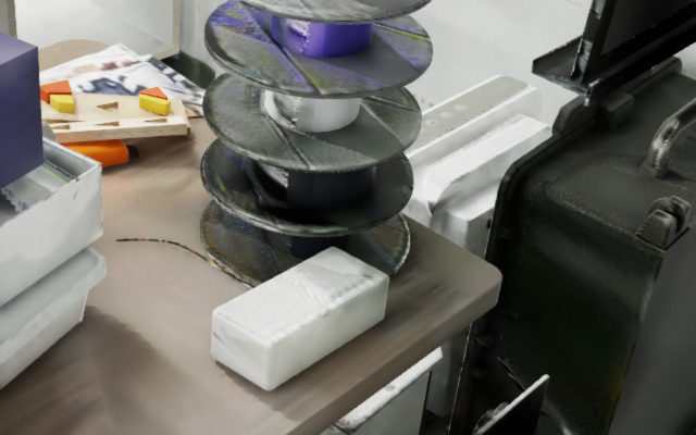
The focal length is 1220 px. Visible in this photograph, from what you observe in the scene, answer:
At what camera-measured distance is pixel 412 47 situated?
3.565 feet

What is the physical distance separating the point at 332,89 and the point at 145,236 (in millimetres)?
268

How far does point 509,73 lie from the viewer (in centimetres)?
231.9

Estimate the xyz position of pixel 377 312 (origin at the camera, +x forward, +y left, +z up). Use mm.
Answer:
(1077, -26, -84)

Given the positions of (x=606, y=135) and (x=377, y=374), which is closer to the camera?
(x=377, y=374)

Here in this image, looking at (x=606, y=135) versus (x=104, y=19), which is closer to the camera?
(x=606, y=135)

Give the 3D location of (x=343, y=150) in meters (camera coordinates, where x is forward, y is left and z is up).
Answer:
(1.066, 0.004, 0.059)

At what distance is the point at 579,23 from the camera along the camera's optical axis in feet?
7.114

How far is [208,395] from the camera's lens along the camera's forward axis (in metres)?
0.997

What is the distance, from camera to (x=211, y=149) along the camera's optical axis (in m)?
1.166

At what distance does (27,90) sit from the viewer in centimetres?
94.4

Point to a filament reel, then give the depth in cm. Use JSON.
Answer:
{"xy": [294, 45], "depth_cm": 105.5}

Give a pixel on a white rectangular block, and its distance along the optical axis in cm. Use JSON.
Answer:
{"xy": [340, 293], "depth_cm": 103.6}

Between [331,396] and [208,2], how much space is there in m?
1.753

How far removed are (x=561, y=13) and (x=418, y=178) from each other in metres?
0.537

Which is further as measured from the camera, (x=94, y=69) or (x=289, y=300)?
(x=94, y=69)

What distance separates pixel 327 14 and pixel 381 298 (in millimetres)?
258

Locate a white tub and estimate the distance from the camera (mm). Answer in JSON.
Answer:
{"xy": [30, 328], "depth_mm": 945}

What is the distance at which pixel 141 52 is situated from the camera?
193.5 centimetres

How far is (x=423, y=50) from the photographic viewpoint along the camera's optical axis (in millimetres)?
1083
